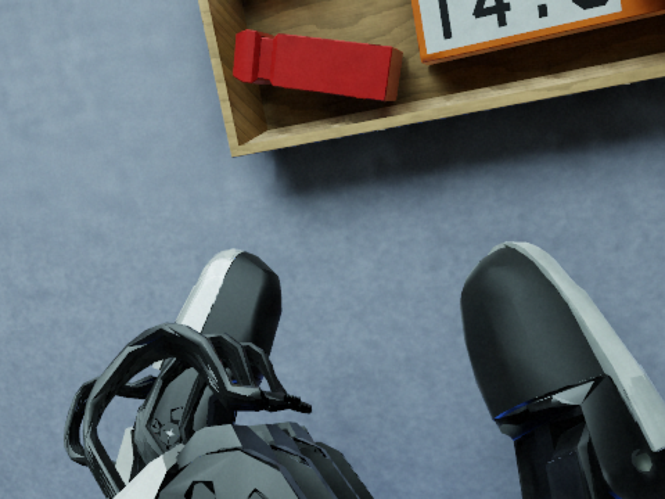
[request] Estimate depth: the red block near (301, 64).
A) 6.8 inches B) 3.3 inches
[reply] A)
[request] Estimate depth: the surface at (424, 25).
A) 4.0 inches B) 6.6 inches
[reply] B)
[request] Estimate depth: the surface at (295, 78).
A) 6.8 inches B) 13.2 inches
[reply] A)
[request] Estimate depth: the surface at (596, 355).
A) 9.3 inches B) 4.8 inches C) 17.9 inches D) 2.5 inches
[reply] B)
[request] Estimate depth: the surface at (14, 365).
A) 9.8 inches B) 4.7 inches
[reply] A)
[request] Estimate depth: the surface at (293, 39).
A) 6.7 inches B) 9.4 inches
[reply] A)
